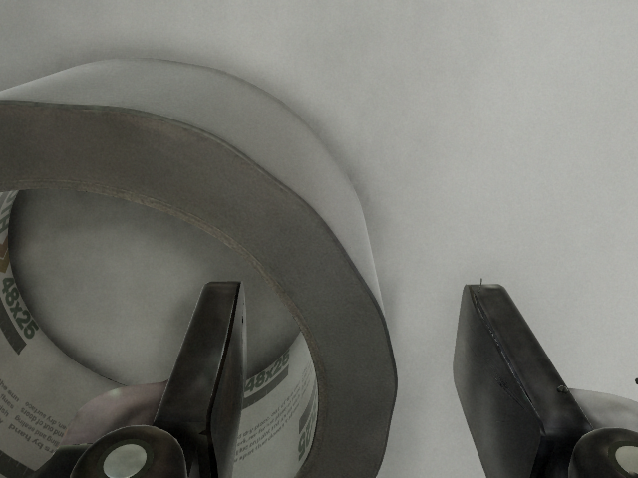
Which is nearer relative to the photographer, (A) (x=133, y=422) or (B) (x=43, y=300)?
(A) (x=133, y=422)

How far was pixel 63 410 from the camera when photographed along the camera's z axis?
0.437 ft

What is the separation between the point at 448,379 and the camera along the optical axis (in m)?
0.152

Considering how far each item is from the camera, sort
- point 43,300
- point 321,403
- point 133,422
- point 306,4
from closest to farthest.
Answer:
point 133,422 < point 321,403 < point 306,4 < point 43,300

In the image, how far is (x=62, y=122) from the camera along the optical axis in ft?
0.240

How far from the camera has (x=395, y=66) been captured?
11.9 cm

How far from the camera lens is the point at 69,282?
13.9 centimetres

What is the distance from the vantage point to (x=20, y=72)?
0.388ft

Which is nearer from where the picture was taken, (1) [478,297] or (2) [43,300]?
(1) [478,297]

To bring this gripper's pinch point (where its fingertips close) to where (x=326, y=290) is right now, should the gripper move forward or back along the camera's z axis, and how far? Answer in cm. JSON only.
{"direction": "back", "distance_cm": 2.1}

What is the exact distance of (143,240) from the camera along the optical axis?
134 mm

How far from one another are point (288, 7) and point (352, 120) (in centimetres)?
2.7

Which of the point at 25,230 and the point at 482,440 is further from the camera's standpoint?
the point at 25,230

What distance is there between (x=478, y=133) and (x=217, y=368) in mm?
81

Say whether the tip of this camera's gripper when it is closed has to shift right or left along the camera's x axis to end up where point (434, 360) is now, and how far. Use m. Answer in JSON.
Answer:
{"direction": "right", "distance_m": 0.026}

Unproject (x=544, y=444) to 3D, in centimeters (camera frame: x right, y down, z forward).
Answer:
(2.7, 2.5, 6.7)

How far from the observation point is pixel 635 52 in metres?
0.118

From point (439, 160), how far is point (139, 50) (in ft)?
0.229

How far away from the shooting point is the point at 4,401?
12.2 centimetres

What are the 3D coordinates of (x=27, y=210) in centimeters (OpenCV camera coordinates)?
(-6.9, -0.7, 13.1)

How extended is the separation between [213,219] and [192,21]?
0.056 meters

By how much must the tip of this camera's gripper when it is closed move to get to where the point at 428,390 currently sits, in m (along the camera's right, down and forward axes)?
(0.025, 0.026, 0.048)

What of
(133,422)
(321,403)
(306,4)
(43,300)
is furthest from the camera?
(43,300)

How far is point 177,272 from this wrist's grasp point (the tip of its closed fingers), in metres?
0.052

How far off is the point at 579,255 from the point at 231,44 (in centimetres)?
9.6

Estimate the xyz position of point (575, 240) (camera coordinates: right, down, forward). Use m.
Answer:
(0.062, 0.000, 0.136)

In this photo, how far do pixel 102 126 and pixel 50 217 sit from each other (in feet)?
0.226
